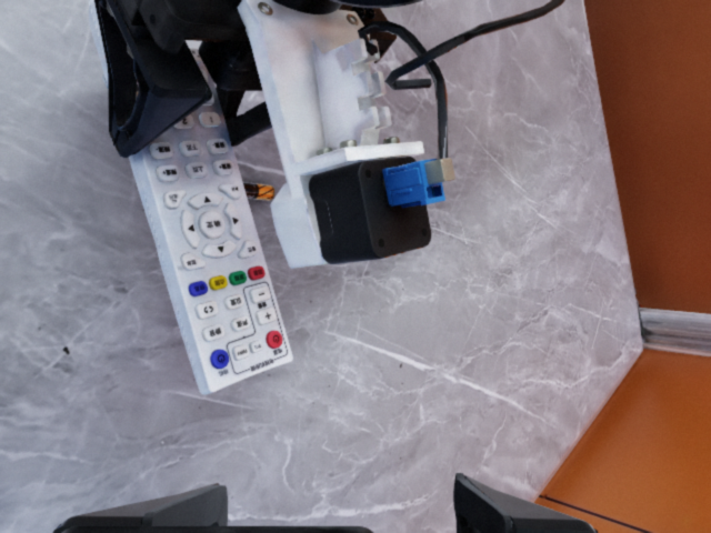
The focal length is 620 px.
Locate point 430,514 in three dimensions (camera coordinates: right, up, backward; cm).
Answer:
(6.7, -22.3, -55.3)

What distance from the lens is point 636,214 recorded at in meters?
0.864

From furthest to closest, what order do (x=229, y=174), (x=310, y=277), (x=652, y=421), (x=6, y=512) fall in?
(x=652, y=421)
(x=310, y=277)
(x=6, y=512)
(x=229, y=174)

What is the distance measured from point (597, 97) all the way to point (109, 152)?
60.7 centimetres

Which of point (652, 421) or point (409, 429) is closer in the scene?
point (409, 429)

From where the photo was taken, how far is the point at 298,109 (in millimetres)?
203

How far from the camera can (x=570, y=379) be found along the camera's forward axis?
721mm

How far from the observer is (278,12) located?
200mm

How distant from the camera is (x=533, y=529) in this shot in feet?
0.446

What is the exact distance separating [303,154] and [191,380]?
225 millimetres

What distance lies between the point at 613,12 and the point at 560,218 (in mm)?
281

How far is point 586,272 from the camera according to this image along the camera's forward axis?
735 mm

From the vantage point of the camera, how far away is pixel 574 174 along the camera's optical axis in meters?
0.710

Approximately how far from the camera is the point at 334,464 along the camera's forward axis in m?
0.469

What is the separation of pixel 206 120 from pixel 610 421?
2.295ft

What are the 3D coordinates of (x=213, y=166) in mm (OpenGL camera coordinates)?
(-66, 47, -288)

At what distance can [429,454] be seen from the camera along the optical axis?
54.7cm

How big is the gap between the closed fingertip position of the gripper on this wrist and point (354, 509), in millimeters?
297

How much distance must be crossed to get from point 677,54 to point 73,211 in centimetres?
70.4

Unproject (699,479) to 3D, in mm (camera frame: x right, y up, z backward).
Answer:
(373, -231, -668)

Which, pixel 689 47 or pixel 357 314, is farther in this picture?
pixel 689 47

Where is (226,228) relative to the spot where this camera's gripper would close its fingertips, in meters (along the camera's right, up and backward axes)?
(-0.055, 0.098, -0.077)

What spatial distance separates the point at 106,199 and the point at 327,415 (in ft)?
0.735

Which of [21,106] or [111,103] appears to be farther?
[21,106]

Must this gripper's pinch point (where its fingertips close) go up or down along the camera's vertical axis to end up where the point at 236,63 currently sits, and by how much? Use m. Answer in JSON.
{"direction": "up", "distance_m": 0.150}

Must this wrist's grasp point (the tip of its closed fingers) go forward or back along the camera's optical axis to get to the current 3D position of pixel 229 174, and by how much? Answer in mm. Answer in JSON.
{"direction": "forward", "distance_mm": 84}

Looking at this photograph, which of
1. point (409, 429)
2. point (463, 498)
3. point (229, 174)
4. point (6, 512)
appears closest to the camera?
point (463, 498)
